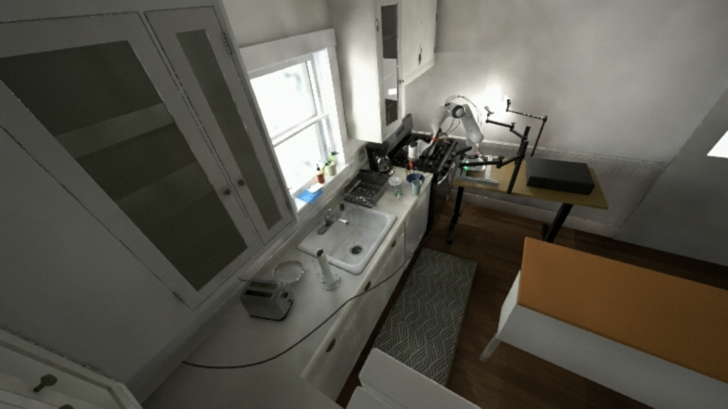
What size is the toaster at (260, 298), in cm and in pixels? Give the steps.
Physical size ≈ 29.8 cm
Edge pixels: (240, 295), (292, 303)
Apparent size = √((292 − 240)² + (303 − 295)²) = 53 px
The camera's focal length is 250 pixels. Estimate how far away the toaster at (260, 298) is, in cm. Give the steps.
Distance = focal length × physical size / apparent size = 250 × 29.8 / 53 = 140.6 cm
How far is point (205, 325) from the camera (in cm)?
139.0
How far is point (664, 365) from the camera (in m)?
1.161
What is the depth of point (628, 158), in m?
2.292
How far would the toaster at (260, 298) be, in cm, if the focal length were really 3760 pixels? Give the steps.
Distance = focal length × physical size / apparent size = 3760 × 29.8 / 53 = 2114.1 cm
